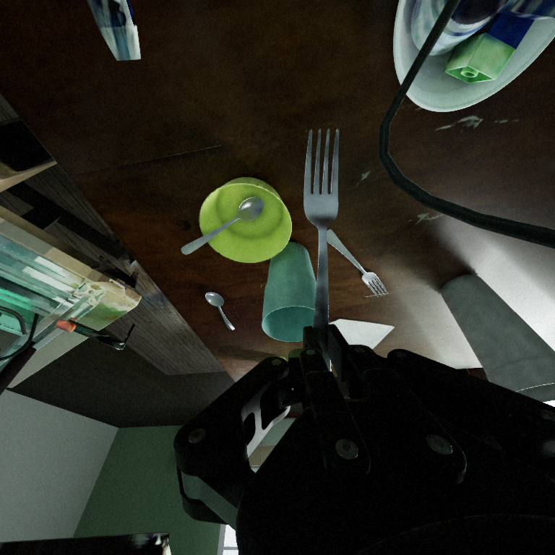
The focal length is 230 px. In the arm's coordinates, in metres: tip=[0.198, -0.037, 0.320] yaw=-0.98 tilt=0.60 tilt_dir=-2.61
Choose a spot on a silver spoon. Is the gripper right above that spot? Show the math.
Silver spoon: pixel (252, 207)
Where the gripper would land: (298, 197)
Error right in the picture ~ -0.067 m
Error up in the picture ~ -0.010 m
Picture right, in the arm's axes = (cos(yaw), sin(yaw)) = (cos(-0.98), sin(-0.98)) = (0.557, -0.830)
Picture up, in the arm's axes = (-sin(yaw), cos(yaw)) = (0.830, 0.557)
Move = error right * picture right + error up * picture up = -0.067 * (0.557, -0.830) + (-0.010) * (0.830, 0.557) = (-0.046, 0.050) m
Goal = tip + move = (0.198, -0.037) + (-0.046, 0.050) = (0.152, 0.013) m
Distance to move = sqrt((-0.046)**2 + 0.050**2) = 0.068 m
Lined up (within 0.02 m)? 0.068 >= 0.02, so no
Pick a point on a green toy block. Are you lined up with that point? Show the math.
Green toy block: pixel (489, 57)
Where the gripper would land: (298, 197)
Error right in the picture ~ 0.144 m
Error up in the picture ~ 0.139 m
Picture right, in the arm's axes = (cos(yaw), sin(yaw)) = (cos(-0.98), sin(-0.98)) = (0.557, -0.830)
Picture up, in the arm's axes = (-sin(yaw), cos(yaw)) = (0.830, 0.557)
Move = error right * picture right + error up * picture up = 0.144 * (0.557, -0.830) + 0.139 * (0.830, 0.557) = (0.196, -0.042) m
Goal = tip + move = (0.198, -0.037) + (0.196, -0.042) = (0.394, -0.079) m
Distance to move = sqrt(0.196**2 + (-0.042)**2) = 0.200 m
Lined up (within 0.02 m)? 0.200 >= 0.02, so no
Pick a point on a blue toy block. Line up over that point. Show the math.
Blue toy block: pixel (504, 31)
Where the gripper would land: (298, 197)
Error right in the picture ~ 0.149 m
Error up in the picture ~ 0.153 m
Picture right, in the arm's axes = (cos(yaw), sin(yaw)) = (cos(-0.98), sin(-0.98)) = (0.557, -0.830)
Picture up, in the arm's axes = (-sin(yaw), cos(yaw)) = (0.830, 0.557)
Move = error right * picture right + error up * picture up = 0.149 * (0.557, -0.830) + 0.153 * (0.830, 0.557) = (0.210, -0.038) m
Goal = tip + move = (0.198, -0.037) + (0.210, -0.038) = (0.408, -0.075) m
Distance to move = sqrt(0.210**2 + (-0.038)**2) = 0.213 m
Lined up already (within 0.02 m)? 0.213 >= 0.02, so no
